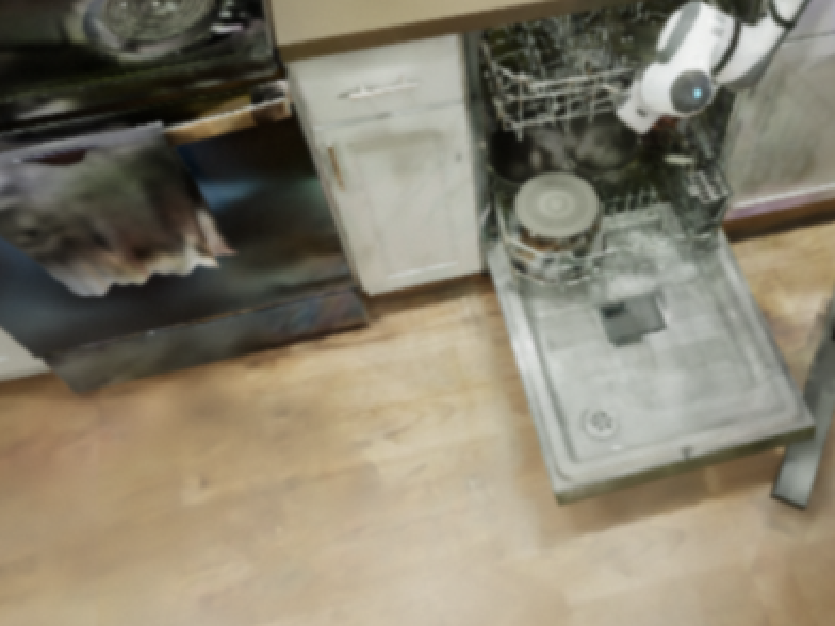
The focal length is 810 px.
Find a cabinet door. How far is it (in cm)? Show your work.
Position in the image: (418, 209)
Edges: (341, 211), (472, 186)
Apparent size = √((472 - 341)² + (211 - 186)²) = 133 px
Physical size ≈ 29.2 cm
Distance from the camera = focal length · physical size / apparent size = 810 · 29.2 / 133 = 177.8 cm
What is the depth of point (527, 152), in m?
2.00
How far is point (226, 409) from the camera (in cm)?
203.1
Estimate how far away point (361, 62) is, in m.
1.44
